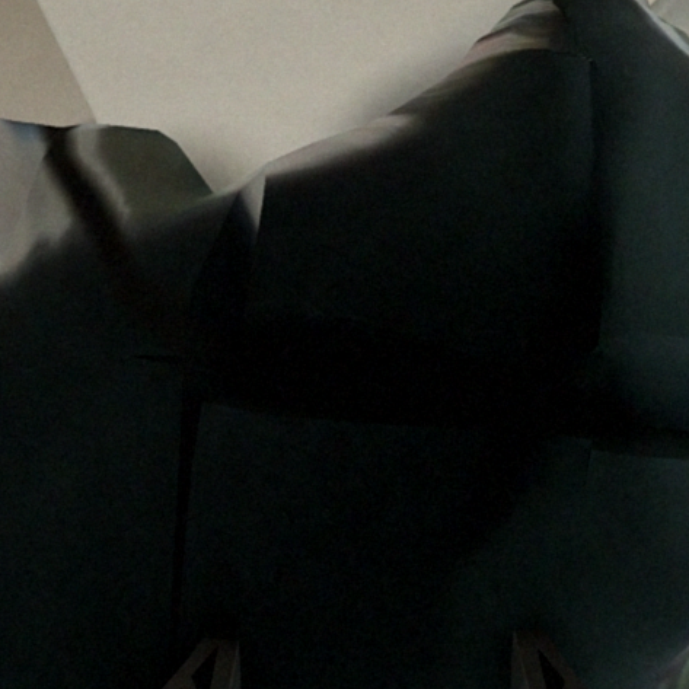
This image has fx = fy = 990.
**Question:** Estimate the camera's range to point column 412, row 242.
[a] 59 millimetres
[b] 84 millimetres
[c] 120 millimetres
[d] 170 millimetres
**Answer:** [c]

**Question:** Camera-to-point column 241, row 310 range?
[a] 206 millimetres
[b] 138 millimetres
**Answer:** [b]

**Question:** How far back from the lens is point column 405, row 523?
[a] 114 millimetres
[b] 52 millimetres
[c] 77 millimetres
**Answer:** [a]

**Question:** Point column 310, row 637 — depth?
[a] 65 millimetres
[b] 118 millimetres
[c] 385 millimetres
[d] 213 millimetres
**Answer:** [b]

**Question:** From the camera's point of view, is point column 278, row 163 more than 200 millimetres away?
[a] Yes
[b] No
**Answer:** [b]

